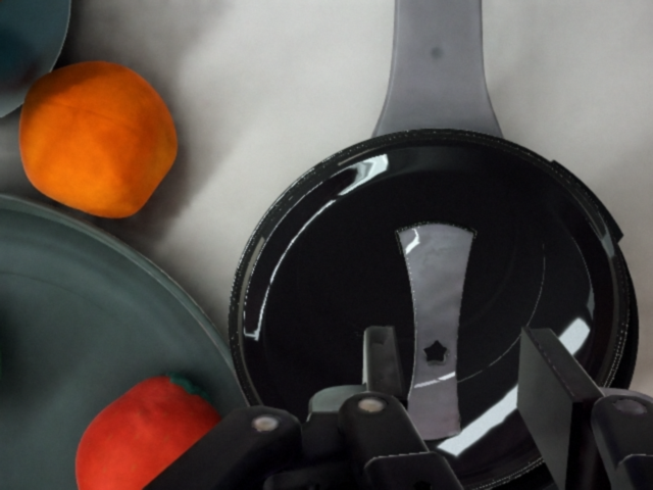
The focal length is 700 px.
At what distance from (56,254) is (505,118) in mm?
184

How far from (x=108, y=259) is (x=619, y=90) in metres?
0.207

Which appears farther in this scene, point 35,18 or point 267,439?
point 35,18

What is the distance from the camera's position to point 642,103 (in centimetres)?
26.1

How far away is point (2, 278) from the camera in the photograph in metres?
0.284

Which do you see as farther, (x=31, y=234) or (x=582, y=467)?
(x=31, y=234)

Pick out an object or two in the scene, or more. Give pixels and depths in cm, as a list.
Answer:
- orange fruit (110,113): 23.2 cm

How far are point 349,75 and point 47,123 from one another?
110 millimetres

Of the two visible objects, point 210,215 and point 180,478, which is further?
point 210,215

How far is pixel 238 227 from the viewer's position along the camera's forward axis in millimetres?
281

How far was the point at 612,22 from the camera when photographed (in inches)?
10.10

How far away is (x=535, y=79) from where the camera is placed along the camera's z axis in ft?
0.860

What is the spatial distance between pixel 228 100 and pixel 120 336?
10.5cm

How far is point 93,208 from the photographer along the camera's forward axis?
0.246 meters

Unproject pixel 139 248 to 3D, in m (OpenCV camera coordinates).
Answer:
(-0.077, 0.001, 0.285)

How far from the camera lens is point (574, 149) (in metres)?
0.266

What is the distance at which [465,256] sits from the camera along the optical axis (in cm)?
18.0

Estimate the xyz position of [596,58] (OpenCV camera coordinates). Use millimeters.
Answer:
(100, -69, 259)
